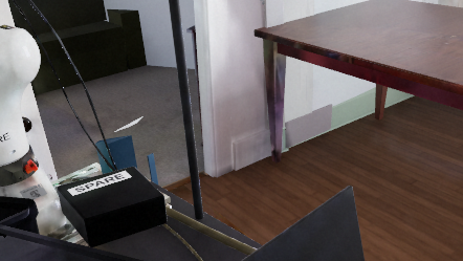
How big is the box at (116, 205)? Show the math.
Physical size ≈ 15.4 cm
Endpoints: (67, 218), (162, 193)
Size in the image = √((162 - 67)² + (218 - 193)²) = 98 px
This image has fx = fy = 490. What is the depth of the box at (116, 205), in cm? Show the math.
Depth = focal length × physical size / size in the image = 490 × 15.4 / 98 = 77.0 cm
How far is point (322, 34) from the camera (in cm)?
233.3
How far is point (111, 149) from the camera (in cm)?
107.1
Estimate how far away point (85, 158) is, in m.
3.031
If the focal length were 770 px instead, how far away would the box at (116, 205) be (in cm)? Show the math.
Depth = focal length × physical size / size in the image = 770 × 15.4 / 98 = 121.0 cm
